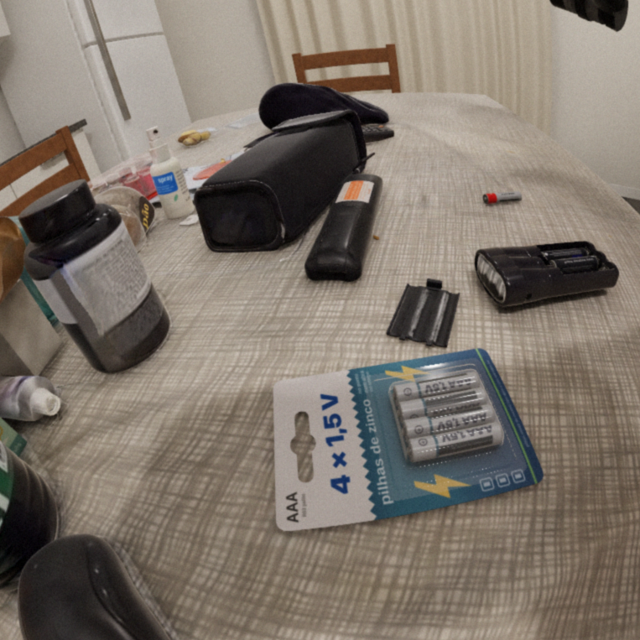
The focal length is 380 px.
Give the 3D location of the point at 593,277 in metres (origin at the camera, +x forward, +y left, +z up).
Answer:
(0.216, -0.187, 0.034)

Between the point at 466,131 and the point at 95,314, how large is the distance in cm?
64.0

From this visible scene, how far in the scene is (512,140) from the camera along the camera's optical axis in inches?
21.20

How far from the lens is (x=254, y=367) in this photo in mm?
220

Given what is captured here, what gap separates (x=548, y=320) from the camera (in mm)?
220

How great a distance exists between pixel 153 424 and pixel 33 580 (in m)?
0.112

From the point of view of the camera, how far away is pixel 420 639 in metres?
0.097

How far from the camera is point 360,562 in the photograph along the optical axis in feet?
0.426

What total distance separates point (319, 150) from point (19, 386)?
324mm

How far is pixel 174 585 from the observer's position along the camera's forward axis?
0.126 m

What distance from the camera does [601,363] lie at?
7.38 inches

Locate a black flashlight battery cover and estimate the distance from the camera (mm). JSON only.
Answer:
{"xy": [431, 314], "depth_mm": 233}

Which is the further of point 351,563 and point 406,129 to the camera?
point 406,129

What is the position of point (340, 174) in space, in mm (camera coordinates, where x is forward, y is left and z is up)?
(396, -24, 158)

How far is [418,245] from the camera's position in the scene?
0.990ft

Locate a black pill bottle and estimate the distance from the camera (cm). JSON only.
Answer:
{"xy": [132, 326], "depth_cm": 22.0}

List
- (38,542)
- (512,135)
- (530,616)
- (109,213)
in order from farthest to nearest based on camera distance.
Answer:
1. (512,135)
2. (109,213)
3. (38,542)
4. (530,616)

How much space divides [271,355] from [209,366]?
3.9 centimetres

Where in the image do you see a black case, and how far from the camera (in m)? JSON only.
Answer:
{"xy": [252, 202], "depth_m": 0.296}

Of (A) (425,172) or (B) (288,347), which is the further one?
(A) (425,172)
